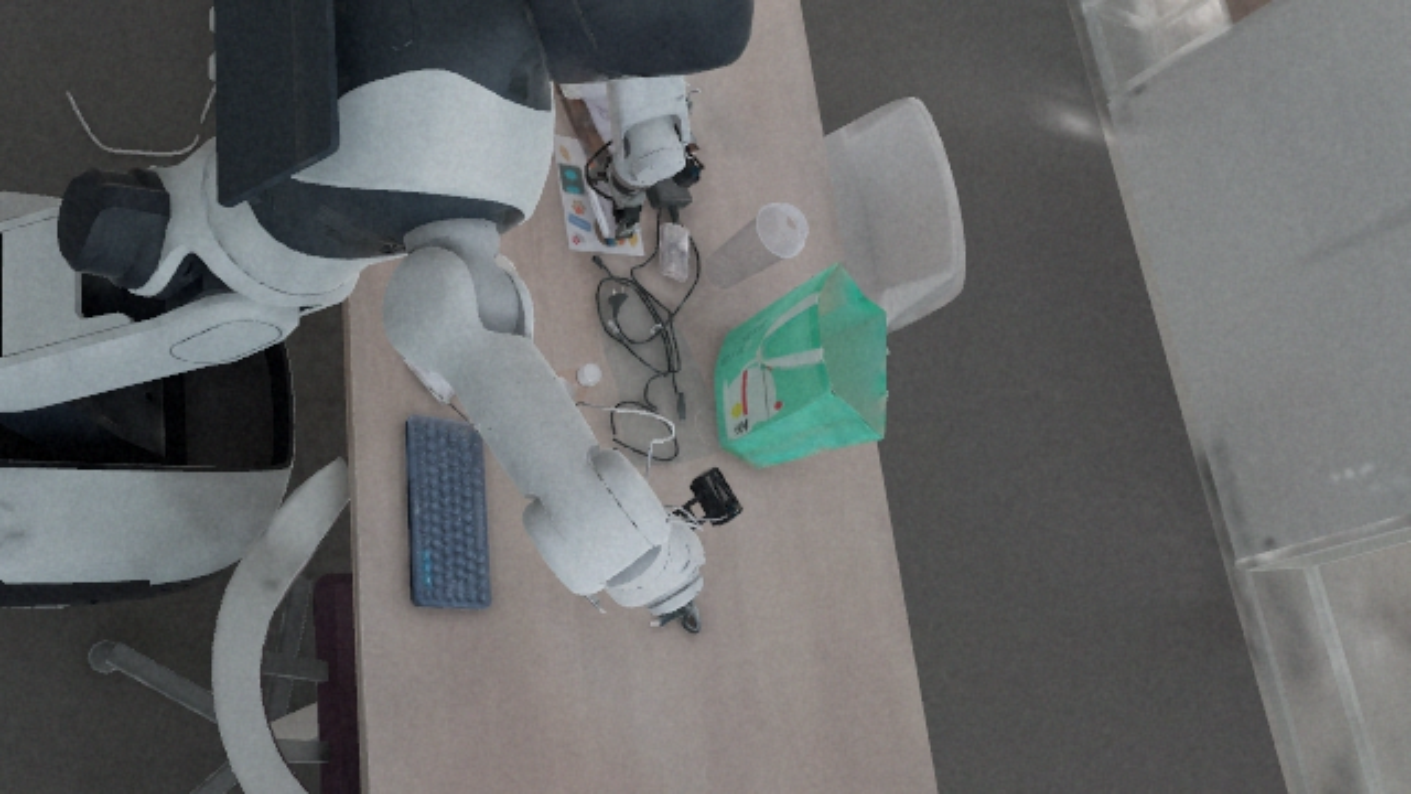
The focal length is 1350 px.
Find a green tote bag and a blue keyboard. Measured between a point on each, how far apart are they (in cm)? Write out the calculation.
Green tote bag: pixel (801, 349), depth ≈ 206.7 cm
Blue keyboard: pixel (433, 455), depth ≈ 185.9 cm
Gap across the image ≈ 54.5 cm
Depth gap = 206.7 − 185.9 = 20.8 cm
Total distance = √(gap across the image² + depth gap²) = √(54.5² + 20.8²) = 58.3 cm
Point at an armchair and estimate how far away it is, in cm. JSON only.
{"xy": [239, 689], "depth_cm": 166.9}
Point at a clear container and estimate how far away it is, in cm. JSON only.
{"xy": [737, 256], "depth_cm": 221.6}
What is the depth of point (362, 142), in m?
1.316
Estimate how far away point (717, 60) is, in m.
1.293
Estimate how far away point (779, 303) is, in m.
2.201
